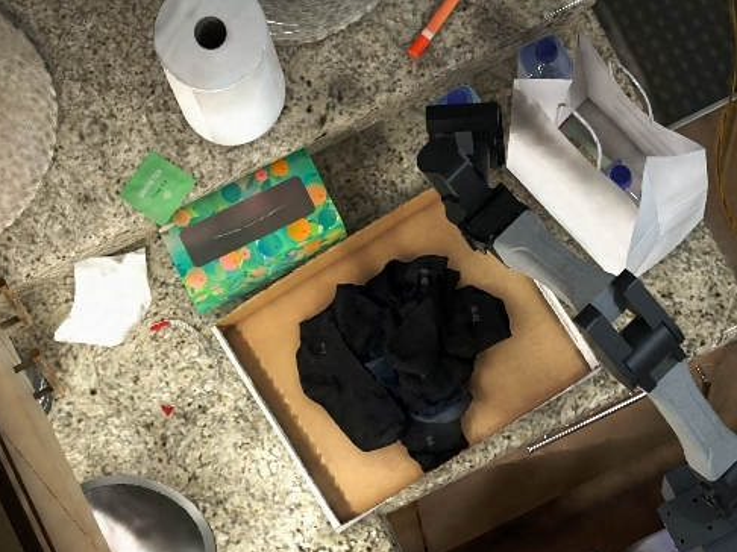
- the white paper bag at pixel (683, 182) camera distance: 442 cm
- the green flat packet at pixel (144, 194) / the crumpled white tissue at pixel (126, 302) distance: 17 cm
- viewer distance to the crumpled white tissue at pixel (126, 302): 464 cm
- real distance the white paper towel roll at pixel (228, 35) to the white paper bag at pixel (683, 182): 61 cm
- the green flat packet at pixel (144, 194) z-depth: 456 cm
- distance the green floral tissue box at pixel (269, 237) to the spot at pixel (52, 387): 68 cm
